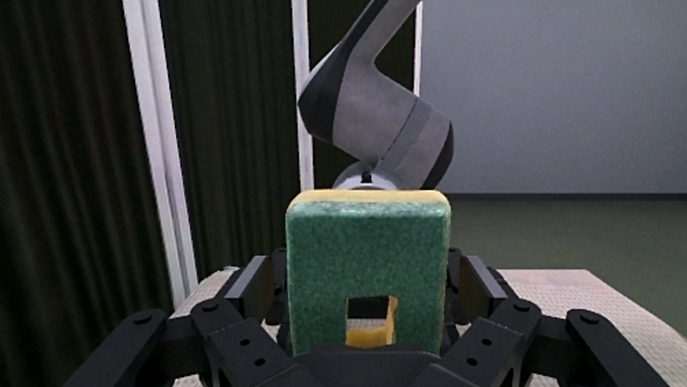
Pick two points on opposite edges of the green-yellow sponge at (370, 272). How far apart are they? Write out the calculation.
Actual size ≈ 6.5 cm
Edge pixels: (286, 271), (446, 273)
Apparent size = √((446 - 286)² + (273 - 271)²) = 160 px
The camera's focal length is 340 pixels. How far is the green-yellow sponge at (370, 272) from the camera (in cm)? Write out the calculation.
Distance = focal length · actual size / apparent size = 340 · 6.5 / 160 = 13.8 cm
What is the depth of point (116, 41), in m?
0.554
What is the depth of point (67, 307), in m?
0.536
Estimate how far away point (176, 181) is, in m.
0.663
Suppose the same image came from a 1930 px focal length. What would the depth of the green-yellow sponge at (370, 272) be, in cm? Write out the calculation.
Distance = focal length · actual size / apparent size = 1930 · 6.5 / 160 = 78.4 cm
